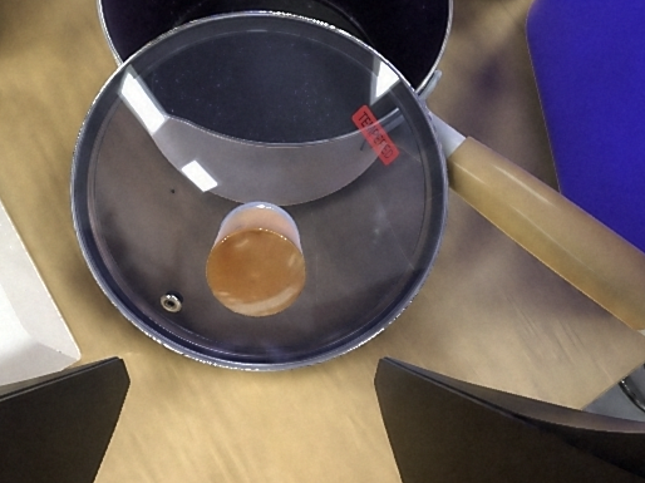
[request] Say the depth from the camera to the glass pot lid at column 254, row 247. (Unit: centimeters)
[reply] 13.8 cm
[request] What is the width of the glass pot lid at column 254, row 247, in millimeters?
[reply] 169 mm
